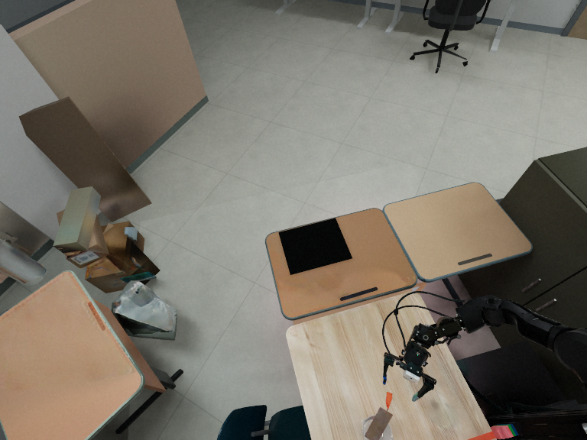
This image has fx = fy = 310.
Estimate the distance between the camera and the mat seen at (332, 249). approximately 1.47 m
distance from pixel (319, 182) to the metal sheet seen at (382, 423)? approximately 1.97 m
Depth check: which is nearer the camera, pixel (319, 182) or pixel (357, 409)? pixel (357, 409)
